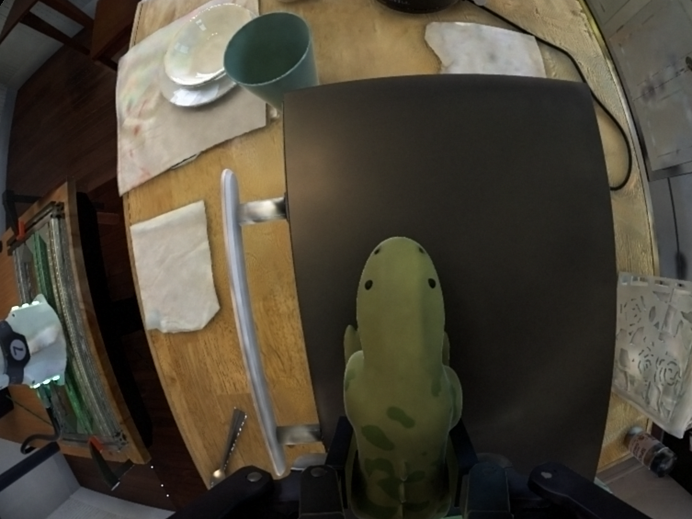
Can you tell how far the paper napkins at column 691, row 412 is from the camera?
6.6 inches
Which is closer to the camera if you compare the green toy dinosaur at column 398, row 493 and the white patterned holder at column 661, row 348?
the green toy dinosaur
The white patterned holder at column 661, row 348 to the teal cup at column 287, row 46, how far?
21.3 inches
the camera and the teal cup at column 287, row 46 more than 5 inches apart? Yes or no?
yes
